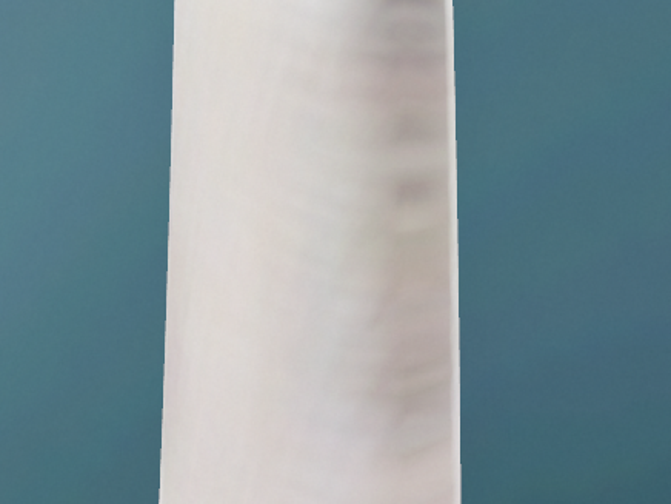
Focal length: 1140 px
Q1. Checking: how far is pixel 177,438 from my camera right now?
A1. Pixel 177,438 has a depth from the camera of 80 mm.

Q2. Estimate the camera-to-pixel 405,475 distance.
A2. Relative to the camera, pixel 405,475 sits at a depth of 78 mm.

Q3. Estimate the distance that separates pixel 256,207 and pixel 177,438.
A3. Going straight from pixel 256,207 to pixel 177,438 covers 18 mm.

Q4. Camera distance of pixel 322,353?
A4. Looking through the camera, pixel 322,353 is about 75 mm away.

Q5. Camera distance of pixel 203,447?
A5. The distance between the lens and pixel 203,447 is 78 mm.

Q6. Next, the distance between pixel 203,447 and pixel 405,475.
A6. A string stretched from pixel 203,447 to pixel 405,475 would measure 14 mm.

